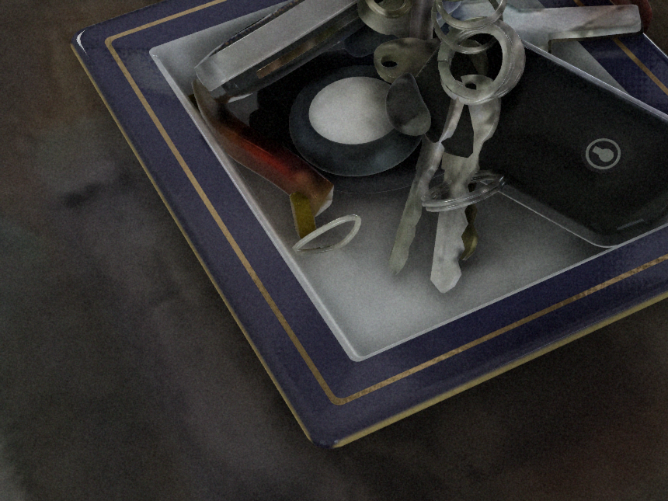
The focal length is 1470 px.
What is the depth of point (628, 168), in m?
0.370
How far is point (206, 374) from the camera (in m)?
0.372
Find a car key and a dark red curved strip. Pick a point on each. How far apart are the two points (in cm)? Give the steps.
Car key: at (292, 42), depth: about 39.6 cm
Dark red curved strip: at (230, 130), depth: about 40.4 cm
Difference in the image plane: about 2.9 cm
Depth difference = 40.4 - 39.6 = 0.8 cm
Total distance = sqrt(difference in the image plane^2 + depth difference^2) = sqrt(2.9^2 + 0.8^2) = 3.0 cm
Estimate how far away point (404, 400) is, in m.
0.333
